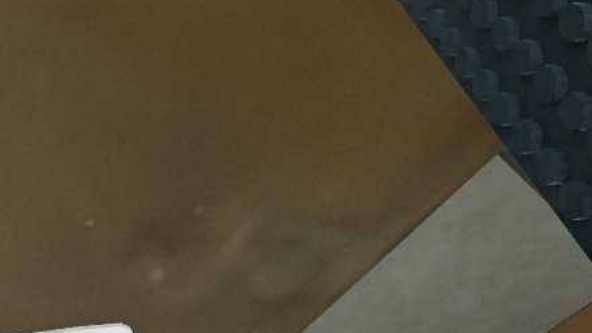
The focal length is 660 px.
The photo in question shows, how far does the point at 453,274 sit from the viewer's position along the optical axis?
5.495 ft

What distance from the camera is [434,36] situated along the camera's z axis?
8.1cm

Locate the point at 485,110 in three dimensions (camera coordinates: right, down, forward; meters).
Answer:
(0.019, -0.006, 0.074)

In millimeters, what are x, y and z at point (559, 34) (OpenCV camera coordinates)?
(22, -12, 62)

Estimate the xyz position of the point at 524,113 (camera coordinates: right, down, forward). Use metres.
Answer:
(0.020, -0.005, 0.067)

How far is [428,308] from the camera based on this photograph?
172.7 centimetres

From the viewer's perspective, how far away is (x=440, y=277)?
166.7 centimetres

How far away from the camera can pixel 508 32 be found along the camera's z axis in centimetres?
6.7

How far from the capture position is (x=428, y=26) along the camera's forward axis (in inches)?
3.20

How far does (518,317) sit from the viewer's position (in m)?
1.869

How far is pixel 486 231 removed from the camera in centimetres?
161.6

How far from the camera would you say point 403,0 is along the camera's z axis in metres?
0.087
